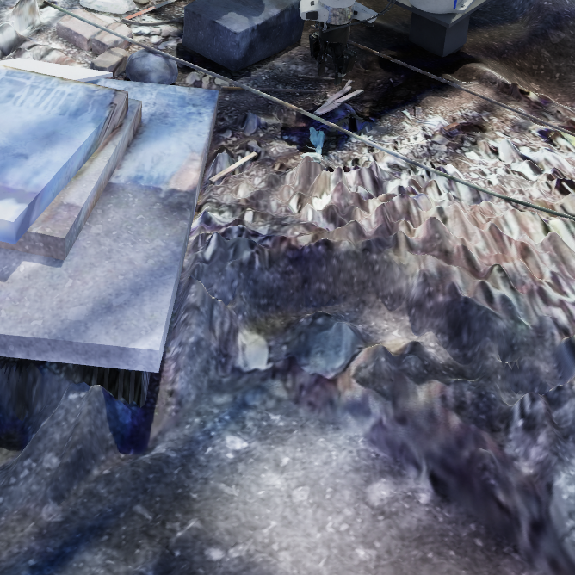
- What's the straight distance from the long thin rod at (566, 216) over to the grey concrete block at (242, 6), in meters?
= 1.08
- Tell me if the pale wood strip at (327, 107) is nearer to the camera than 3 m. (Y/N)
= N
- Which of the two, the spot at pixel (222, 13) or the flat rectangular slab at (69, 213), is further from the camera?
= spot at pixel (222, 13)
